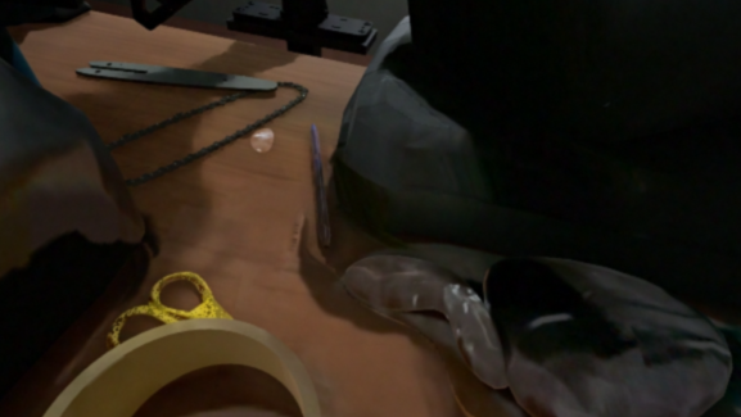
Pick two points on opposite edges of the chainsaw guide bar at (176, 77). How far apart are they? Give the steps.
True size ≈ 19.7 cm
Edges: (82, 68), (277, 87)
Apparent size = sqrt((277 - 82)^2 + (87 - 68)^2) = 196 px
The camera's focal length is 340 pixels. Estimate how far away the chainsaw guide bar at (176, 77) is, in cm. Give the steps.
Depth = focal length * true size / apparent size = 340 * 19.7 / 196 = 34.2 cm
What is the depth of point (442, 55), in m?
0.25
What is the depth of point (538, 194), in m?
0.19
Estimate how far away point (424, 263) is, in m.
0.20
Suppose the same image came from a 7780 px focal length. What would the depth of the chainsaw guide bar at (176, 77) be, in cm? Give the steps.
Depth = focal length * true size / apparent size = 7780 * 19.7 / 196 = 782.0 cm
